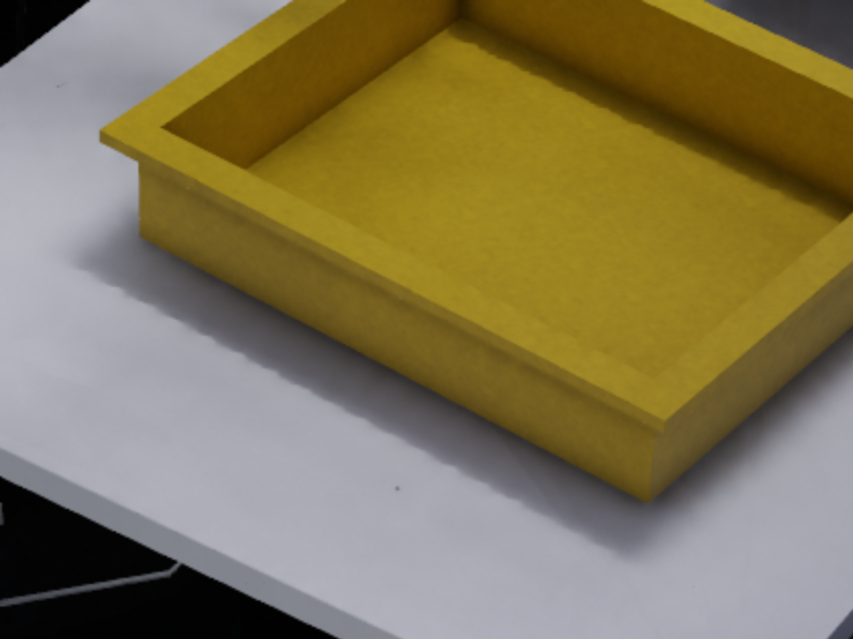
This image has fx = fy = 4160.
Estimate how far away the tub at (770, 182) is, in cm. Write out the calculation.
True size ~ 35.4 cm
Opposite edges: (258, 24), (844, 331)
Apparent size = sqrt((844 - 258)**2 + (331 - 24)**2) = 662 px
Distance = focal length * true size / apparent size = 4160 * 35.4 / 662 = 222.5 cm
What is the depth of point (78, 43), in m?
2.29
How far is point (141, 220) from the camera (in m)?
2.16
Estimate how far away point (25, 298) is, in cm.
212.1
